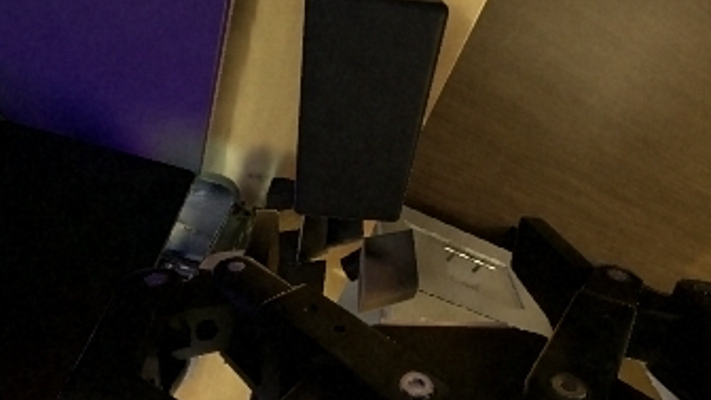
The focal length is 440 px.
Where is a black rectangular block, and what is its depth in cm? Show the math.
Pixel: (379, 73)
Opposite edges: (300, 94), (427, 105)
Apparent size = sqrt((427 - 300)**2 + (105 - 94)**2) = 127 px
Actual size ~ 7.3 cm
Distance from the camera = focal length * actual size / apparent size = 440 * 7.3 / 127 = 25.3 cm
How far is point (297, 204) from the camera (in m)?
0.301
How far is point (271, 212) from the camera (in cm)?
15.1
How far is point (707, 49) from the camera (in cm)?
99.8
